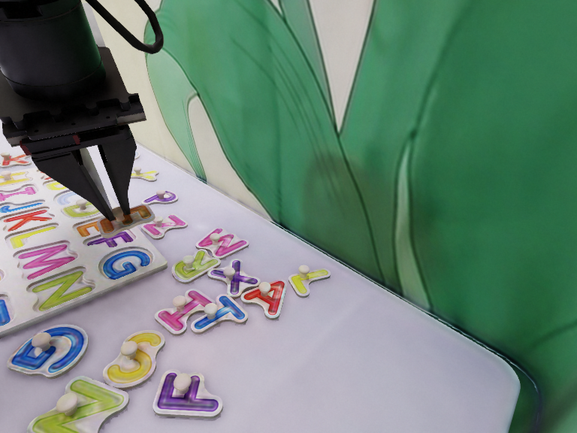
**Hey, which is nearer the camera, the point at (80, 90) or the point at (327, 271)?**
the point at (80, 90)

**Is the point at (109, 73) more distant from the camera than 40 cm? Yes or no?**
no

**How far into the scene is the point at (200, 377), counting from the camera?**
approx. 22.5 cm

